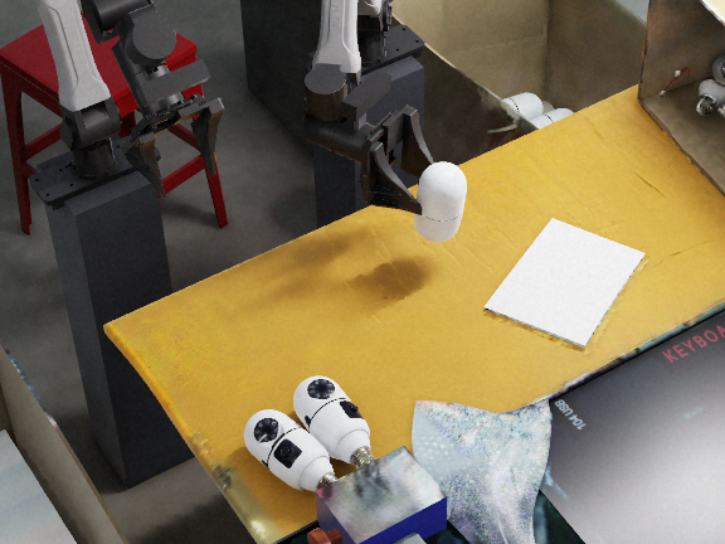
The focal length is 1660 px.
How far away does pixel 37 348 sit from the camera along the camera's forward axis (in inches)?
128.13

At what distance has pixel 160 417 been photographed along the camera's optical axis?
292.9cm

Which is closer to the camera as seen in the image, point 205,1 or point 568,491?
point 568,491

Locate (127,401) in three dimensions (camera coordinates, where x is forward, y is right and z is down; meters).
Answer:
(2.853, -0.404, 0.222)

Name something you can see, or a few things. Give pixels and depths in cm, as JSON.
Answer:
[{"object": "small rectangular box", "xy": [413, 496], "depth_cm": 206.4}, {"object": "red stool", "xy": [37, 76], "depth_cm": 309.8}, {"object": "white paper sheet", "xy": [546, 292], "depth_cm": 237.3}]

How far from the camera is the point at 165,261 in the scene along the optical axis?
8.832 ft

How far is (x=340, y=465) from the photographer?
2171mm

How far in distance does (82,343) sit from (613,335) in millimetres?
977

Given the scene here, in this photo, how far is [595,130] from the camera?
2631mm

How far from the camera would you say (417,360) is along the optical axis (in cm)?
229.7

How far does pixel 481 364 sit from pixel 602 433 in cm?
19.4

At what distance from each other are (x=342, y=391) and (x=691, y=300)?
51.8 cm

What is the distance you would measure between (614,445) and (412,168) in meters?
0.498

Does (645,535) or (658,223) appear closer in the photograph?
(645,535)

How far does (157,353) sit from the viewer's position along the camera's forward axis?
2316 millimetres

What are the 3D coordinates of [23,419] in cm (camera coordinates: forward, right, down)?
(267.0, -54.7, 23.9)

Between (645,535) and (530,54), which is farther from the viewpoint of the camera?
(530,54)

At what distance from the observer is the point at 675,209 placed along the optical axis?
249.9 centimetres
